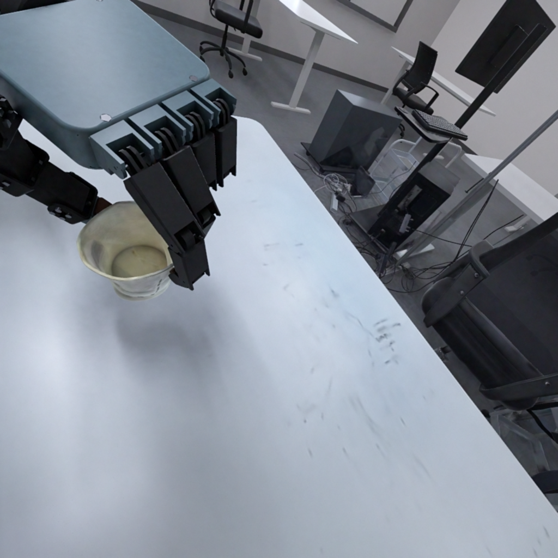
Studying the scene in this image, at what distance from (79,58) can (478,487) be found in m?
0.56

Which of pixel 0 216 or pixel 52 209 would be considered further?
pixel 0 216

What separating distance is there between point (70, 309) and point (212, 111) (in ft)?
0.81

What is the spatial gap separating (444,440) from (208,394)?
314 mm

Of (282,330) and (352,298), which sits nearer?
(282,330)

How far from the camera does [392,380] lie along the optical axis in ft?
1.26

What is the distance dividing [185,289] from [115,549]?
238 mm

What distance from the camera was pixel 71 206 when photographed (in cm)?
20.1

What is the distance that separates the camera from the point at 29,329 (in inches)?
10.28

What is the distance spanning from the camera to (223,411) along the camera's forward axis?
11.10 inches

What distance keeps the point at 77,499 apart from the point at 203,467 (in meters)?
0.09

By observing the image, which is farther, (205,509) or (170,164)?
(205,509)

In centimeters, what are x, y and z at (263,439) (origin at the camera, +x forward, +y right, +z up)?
(28.0, -1.6, -16.5)

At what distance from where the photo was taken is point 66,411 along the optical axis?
0.775ft

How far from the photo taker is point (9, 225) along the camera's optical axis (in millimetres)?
314

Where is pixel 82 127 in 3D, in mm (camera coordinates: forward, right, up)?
(142, -102, 79)

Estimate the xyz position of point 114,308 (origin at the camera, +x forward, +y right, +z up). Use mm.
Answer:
(302, -183, -33)

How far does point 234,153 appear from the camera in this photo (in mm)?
223

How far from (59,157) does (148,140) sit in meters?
0.36

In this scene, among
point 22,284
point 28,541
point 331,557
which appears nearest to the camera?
point 28,541

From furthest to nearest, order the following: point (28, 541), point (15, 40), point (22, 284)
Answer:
1. point (22, 284)
2. point (28, 541)
3. point (15, 40)

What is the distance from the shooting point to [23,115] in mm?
159

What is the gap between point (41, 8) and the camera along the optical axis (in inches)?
6.40
